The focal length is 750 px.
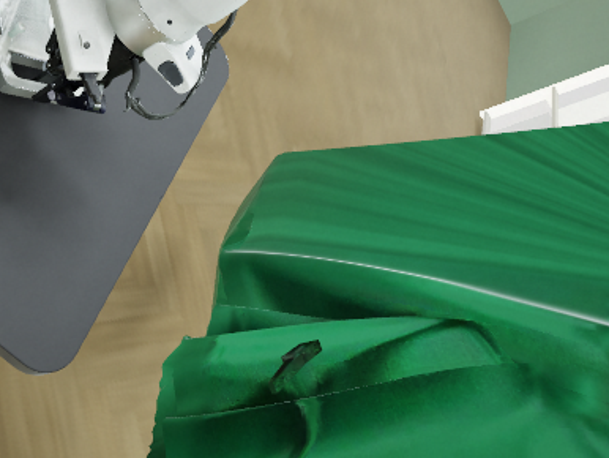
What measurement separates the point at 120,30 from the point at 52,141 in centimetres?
21.7

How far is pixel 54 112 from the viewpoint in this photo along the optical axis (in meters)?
0.966

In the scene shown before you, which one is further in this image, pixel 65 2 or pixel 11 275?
pixel 11 275

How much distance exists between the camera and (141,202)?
41.34 inches

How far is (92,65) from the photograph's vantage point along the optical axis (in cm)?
76.1

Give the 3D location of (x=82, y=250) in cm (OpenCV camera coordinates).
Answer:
(-27.7, 2.7, 94.4)

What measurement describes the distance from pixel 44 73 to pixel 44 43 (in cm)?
5.9

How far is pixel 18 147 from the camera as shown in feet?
2.971

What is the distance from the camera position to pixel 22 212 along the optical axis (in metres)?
0.886

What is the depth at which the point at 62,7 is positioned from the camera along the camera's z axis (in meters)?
0.763

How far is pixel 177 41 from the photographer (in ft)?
2.671

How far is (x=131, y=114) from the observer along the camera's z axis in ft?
3.550

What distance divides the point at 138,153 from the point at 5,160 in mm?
219

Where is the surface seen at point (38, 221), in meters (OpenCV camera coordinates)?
(-0.317, -0.008, 0.901)

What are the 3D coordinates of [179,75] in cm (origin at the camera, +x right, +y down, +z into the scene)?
(-13.9, -17.0, 83.6)

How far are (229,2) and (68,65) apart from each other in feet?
0.566

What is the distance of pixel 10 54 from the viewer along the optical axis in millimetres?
902

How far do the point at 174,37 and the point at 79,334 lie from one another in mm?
370

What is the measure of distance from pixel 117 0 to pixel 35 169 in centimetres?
24.4
